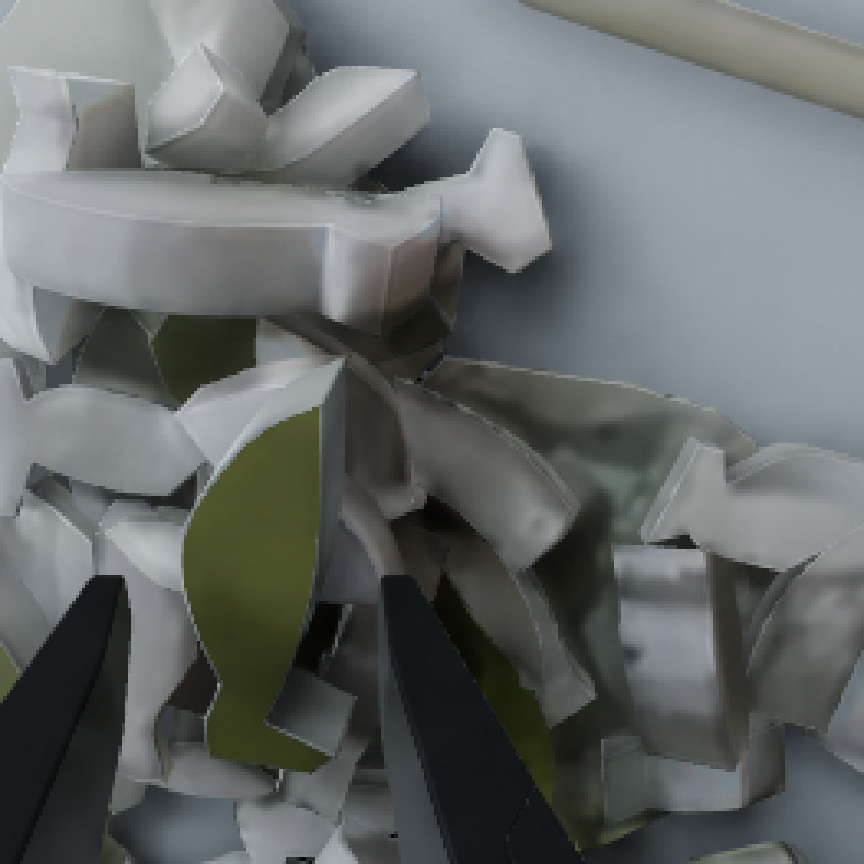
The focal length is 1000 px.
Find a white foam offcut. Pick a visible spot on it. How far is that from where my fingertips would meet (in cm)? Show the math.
Where the fingertips would meet: pixel (253, 599), depth ~ 13.1 cm
White foam offcut: pixel (146, 221), depth ~ 12.7 cm
Forward = object depth - fingertip depth = 12.7 - 13.1 = -0.4 cm
Right of the fingertips ~ -1.4 cm
Down from the fingertips ~ -4.9 cm
Straight-line distance = sqrt(forward**2 + right**2 + down**2) = sqrt((-0.4)**2 + (-1.4)**2 + (-4.9)**2) = 5.1 cm
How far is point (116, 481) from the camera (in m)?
0.153
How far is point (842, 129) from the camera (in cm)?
15.0
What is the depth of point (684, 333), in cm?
16.2
